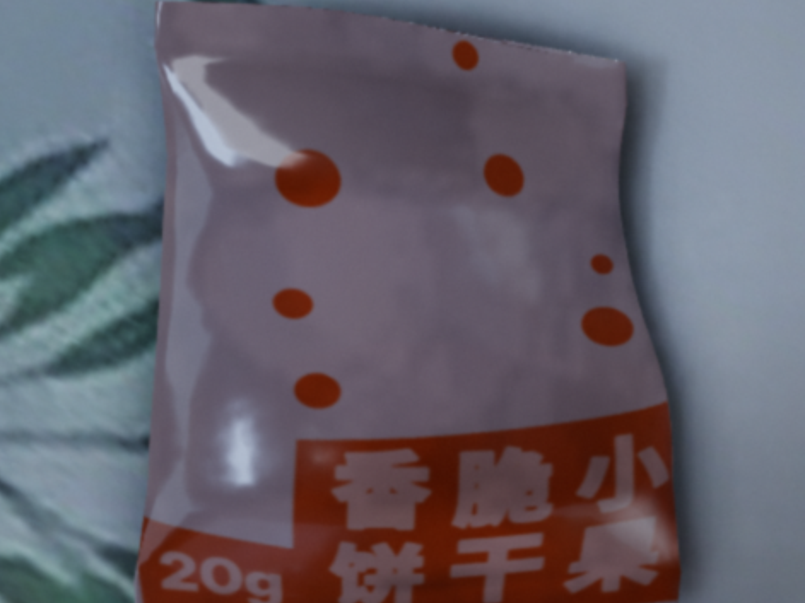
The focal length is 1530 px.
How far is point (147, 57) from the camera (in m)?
0.169
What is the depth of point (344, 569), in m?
0.165
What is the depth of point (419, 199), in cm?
15.5
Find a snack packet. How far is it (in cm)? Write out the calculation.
Position in the image: (368, 272)
Edge pixels: (159, 315), (649, 334)
Size in the image = √((649 − 159)² + (334 − 315)²) = 490 px
True size ≈ 5.2 cm
Depth = focal length × true size / size in the image = 1530 × 5.2 / 490 = 16.2 cm
